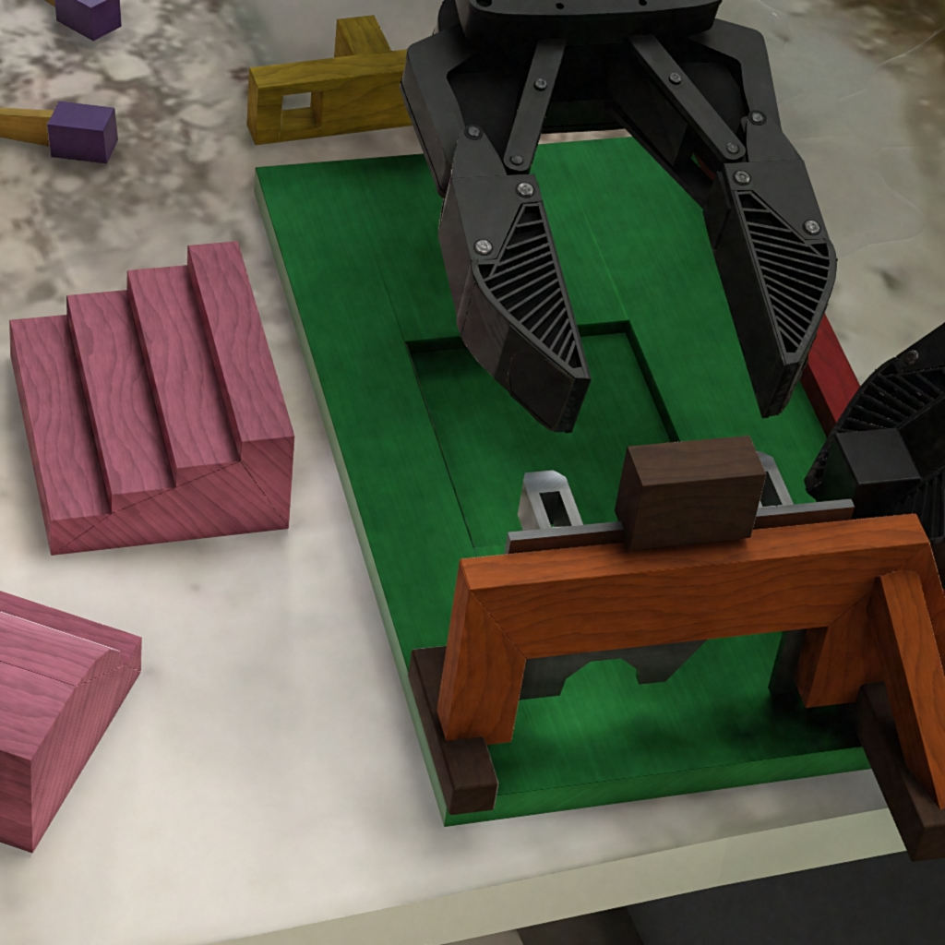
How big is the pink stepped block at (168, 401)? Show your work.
True size ≈ 7.9 cm
Edge pixels: (25, 430), (277, 379)
Size in pixels = √((277 - 25)² + (430 - 379)²) = 257 px
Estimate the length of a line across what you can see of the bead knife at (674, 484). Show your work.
True size ≈ 2.8 cm
Edge pixels: (670, 443), (680, 544)
Size in pixels = √((680 - 670)² + (544 - 443)²) = 101 px
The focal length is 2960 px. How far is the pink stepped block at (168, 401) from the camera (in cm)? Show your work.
Depth = focal length × true size / size in pixels = 2960 × 7.9 / 257 = 91.0 cm
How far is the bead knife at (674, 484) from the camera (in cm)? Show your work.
Depth = focal length × true size / size in pixels = 2960 × 2.8 / 101 = 82.1 cm
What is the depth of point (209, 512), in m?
0.880
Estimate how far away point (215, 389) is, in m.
0.889
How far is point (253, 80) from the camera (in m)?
1.013
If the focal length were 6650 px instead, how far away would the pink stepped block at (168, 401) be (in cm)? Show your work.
Depth = focal length × true size / size in pixels = 6650 × 7.9 / 257 = 204.4 cm
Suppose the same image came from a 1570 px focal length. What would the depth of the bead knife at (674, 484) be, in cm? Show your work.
Depth = focal length × true size / size in pixels = 1570 × 2.8 / 101 = 43.5 cm
